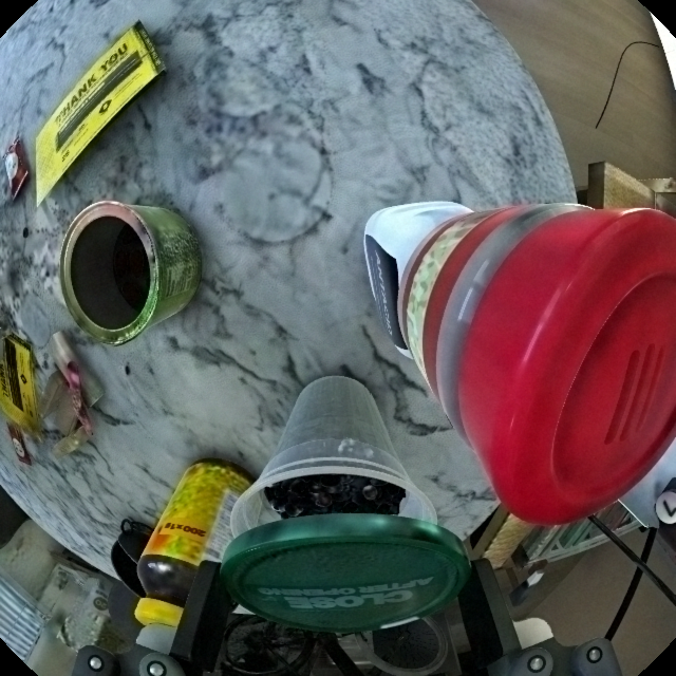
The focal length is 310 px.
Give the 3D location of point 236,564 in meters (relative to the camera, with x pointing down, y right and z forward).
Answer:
(0.067, -0.030, 0.072)

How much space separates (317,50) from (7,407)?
54.7 centimetres

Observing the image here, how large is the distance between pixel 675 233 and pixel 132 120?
0.962ft

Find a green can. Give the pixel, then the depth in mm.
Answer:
[105,311], 181 mm

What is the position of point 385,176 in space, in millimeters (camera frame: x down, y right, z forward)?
(-107, 31, 186)

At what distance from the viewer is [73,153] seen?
14.7 centimetres

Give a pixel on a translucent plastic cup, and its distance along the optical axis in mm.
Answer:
(351,442), 138 mm

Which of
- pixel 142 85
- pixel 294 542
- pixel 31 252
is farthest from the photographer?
pixel 31 252

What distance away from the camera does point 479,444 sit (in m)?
0.03

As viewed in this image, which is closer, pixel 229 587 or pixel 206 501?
pixel 229 587

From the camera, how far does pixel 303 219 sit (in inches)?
7.70

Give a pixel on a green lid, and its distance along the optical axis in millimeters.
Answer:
[408,577], 75 millimeters

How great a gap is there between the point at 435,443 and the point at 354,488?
12.4cm

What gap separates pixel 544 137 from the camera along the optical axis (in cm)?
17.0

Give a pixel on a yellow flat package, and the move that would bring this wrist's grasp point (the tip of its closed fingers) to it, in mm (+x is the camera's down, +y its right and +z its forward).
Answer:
(69, 141), offset (-238, -220, 54)

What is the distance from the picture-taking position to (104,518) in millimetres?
308

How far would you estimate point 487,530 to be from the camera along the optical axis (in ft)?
1.23

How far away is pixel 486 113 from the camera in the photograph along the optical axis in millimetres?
168

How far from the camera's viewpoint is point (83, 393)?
0.22 meters

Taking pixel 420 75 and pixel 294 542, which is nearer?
pixel 294 542
